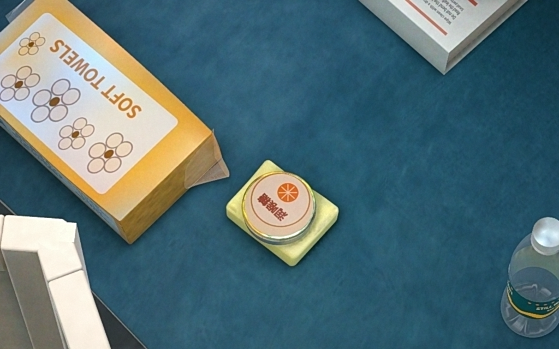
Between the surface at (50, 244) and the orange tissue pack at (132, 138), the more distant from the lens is the orange tissue pack at (132, 138).
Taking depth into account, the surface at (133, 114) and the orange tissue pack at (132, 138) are 0.03 m apart.
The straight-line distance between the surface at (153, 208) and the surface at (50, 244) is 1.06 m.
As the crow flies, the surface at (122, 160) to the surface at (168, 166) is 0.05 m.
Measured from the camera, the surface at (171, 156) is 1.94 m away.
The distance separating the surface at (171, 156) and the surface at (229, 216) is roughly 0.10 m.
